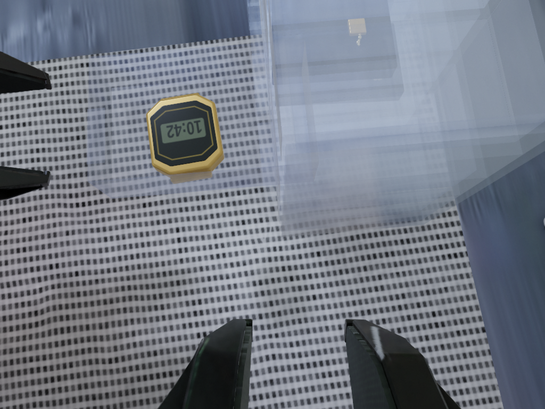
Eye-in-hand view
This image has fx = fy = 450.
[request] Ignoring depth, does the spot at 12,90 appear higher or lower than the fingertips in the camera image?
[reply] The spot at 12,90 is higher in the camera image.
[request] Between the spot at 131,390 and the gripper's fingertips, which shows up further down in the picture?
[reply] In the picture, the spot at 131,390 appears further down.
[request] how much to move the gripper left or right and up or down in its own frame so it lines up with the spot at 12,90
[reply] The gripper should go 4.7 inches left and 1.7 inches up.
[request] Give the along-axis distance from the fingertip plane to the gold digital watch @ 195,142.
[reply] 4.0 inches ahead.
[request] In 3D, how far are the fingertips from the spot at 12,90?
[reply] I'd put it at 6.6 inches.
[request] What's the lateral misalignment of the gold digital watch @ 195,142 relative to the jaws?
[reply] 1.6 inches left.
